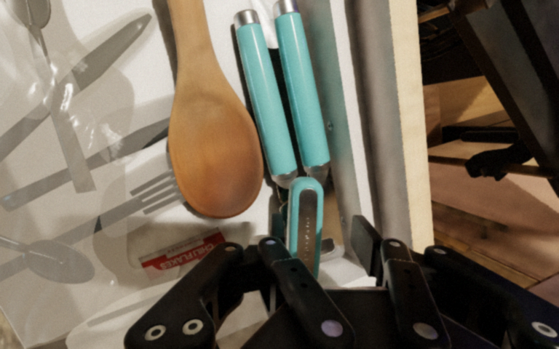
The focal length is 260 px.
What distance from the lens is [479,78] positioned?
3.871ft

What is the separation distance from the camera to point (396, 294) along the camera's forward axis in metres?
0.083

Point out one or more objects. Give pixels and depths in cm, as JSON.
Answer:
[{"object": "red spice packet", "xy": [199, 246], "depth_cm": 21.3}, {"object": "wooden spoon", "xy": [211, 145], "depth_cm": 19.4}]

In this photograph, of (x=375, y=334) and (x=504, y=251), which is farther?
(x=504, y=251)

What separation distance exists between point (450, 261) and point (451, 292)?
22mm

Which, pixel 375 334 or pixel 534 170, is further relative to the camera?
pixel 534 170

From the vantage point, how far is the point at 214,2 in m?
0.186

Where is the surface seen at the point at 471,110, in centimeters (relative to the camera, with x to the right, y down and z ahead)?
(89.8, -30.2, 120.1)

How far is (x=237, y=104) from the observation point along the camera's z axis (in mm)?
183

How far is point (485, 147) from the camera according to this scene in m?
0.896

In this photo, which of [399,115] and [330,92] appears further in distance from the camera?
[330,92]

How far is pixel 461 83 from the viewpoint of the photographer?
1157 millimetres

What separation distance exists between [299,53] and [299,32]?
0.014 m

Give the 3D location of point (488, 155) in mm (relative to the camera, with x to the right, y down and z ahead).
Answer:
(309, -29, 380)

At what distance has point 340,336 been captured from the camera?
0.217 feet

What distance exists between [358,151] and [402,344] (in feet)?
0.436

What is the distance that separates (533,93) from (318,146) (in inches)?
10.67

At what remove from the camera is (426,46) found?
35.1 centimetres
